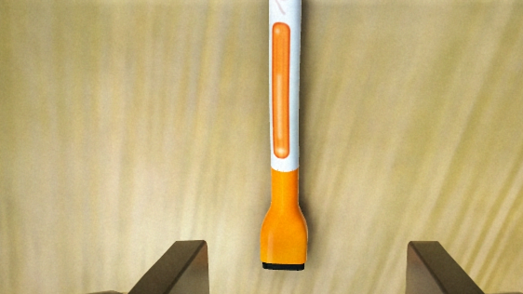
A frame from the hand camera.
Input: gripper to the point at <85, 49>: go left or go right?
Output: Left
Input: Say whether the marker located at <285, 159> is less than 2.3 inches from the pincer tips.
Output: No
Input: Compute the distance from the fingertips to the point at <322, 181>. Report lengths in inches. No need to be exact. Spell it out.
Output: Three inches
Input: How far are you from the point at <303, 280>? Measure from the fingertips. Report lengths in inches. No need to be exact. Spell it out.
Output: Four inches
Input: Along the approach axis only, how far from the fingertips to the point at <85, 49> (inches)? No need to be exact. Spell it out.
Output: Three inches
